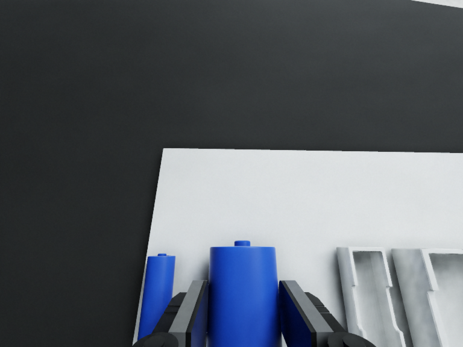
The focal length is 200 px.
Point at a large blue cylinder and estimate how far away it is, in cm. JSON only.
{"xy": [254, 297], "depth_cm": 8.2}
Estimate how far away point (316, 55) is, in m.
0.180
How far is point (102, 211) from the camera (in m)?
0.134
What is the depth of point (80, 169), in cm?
14.5
